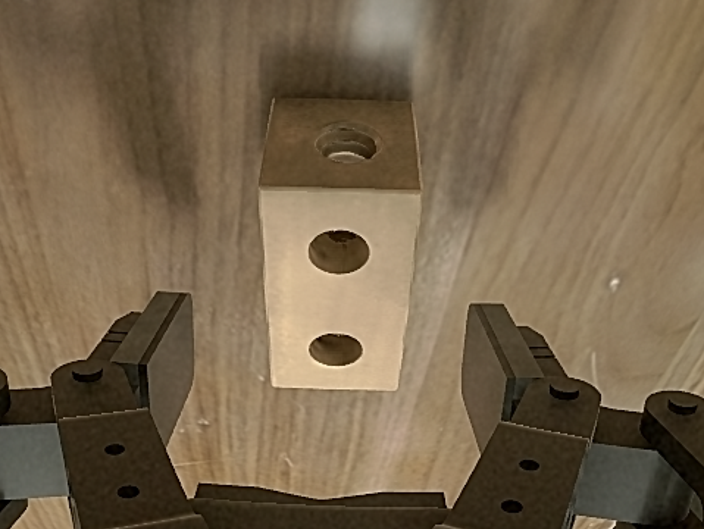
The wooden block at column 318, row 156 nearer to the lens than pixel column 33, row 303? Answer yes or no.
yes
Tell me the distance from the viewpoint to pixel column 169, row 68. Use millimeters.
148 millimeters
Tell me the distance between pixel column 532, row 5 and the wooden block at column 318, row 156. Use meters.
0.052 meters
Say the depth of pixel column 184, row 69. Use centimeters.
14.8 centimeters
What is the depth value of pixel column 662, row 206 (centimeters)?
17.4 centimeters
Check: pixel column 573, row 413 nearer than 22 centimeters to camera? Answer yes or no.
yes
